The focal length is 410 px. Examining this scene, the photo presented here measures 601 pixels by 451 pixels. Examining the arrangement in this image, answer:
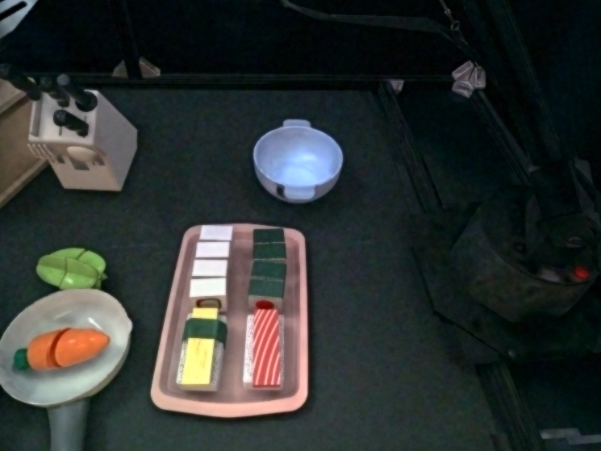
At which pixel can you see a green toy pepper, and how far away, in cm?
(86, 277), 43.6 cm

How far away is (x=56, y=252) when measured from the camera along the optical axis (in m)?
0.46

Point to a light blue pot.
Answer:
(285, 159)

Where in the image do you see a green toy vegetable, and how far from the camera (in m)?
(53, 266), 0.440 m

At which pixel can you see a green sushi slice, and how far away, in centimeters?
[260,252], 46.4 centimeters

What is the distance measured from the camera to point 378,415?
15.85 inches

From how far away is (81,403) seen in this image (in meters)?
0.36

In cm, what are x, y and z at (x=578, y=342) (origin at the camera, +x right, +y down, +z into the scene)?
(28.2, 11.8, 42.0)

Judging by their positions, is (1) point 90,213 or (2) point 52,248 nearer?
(2) point 52,248

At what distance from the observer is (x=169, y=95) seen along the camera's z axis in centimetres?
69.9

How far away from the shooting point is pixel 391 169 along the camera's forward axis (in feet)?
2.05

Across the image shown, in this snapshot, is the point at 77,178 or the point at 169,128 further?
the point at 169,128

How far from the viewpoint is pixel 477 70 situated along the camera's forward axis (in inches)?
29.41

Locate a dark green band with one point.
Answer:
[196,328]

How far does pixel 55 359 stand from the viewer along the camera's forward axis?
386 millimetres

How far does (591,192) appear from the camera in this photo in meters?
0.34

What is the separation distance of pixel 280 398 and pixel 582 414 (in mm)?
305

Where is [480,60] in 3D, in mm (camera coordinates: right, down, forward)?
(127, -117, 292)

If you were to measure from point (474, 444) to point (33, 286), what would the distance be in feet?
1.59

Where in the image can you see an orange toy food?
(81,348)

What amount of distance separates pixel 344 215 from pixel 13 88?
1.441 feet

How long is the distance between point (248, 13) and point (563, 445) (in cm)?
68.5
